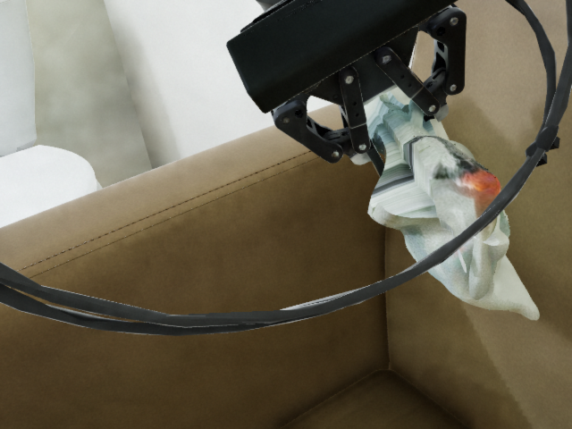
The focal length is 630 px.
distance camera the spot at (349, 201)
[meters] about 0.573 m
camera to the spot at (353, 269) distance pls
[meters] about 0.606 m
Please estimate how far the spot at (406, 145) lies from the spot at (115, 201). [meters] about 0.239 m
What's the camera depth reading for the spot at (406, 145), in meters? about 0.403 m
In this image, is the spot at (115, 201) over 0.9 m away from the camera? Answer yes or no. no
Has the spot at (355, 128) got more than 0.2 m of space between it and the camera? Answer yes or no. yes
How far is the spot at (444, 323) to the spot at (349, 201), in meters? about 0.138 m
